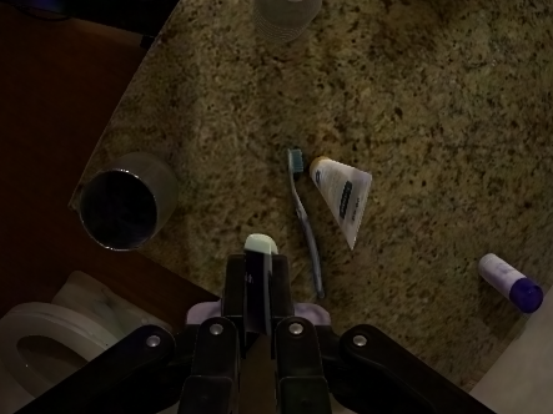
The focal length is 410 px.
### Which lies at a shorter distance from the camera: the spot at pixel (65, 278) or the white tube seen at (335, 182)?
Going with the white tube seen at (335, 182).

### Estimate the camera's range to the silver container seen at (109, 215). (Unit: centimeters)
About 41.2 cm from the camera.

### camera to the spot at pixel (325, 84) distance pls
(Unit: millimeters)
I'd estimate 433 mm.

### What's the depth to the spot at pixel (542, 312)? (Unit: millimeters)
The camera is 436 mm from the spot at pixel (542, 312).

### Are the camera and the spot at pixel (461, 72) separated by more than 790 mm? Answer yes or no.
no

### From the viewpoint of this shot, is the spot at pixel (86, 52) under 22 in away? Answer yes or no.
no

